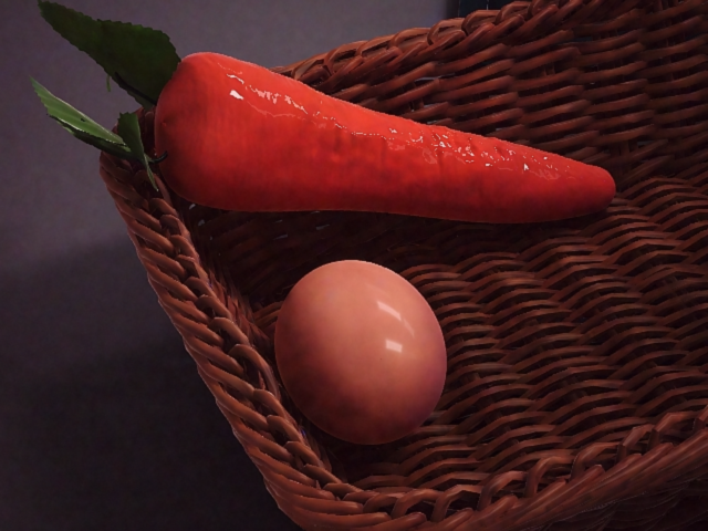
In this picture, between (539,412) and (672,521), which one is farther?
(539,412)

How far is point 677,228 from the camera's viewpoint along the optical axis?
62.1cm

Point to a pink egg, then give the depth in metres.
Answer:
(364,315), 0.524 metres

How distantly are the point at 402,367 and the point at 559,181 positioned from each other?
0.105 metres

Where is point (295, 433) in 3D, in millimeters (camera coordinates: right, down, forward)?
(-13, 38, 477)

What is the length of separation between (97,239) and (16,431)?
88 millimetres

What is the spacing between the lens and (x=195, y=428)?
575 millimetres

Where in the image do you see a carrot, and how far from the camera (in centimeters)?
(272, 139), 55.5 centimeters

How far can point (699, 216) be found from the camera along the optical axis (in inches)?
24.24

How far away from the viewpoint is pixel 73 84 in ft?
2.344

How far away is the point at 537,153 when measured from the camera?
0.601 m

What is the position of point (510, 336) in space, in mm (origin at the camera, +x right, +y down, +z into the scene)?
(43, 20, 577)

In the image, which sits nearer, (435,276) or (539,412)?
(539,412)

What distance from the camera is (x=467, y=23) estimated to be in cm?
61.8

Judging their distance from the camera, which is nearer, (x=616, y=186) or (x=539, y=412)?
(x=539, y=412)

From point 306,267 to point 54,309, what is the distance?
77 mm

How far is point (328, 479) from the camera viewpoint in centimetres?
46.5

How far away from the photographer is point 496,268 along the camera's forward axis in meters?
0.602

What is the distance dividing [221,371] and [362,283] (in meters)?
0.055
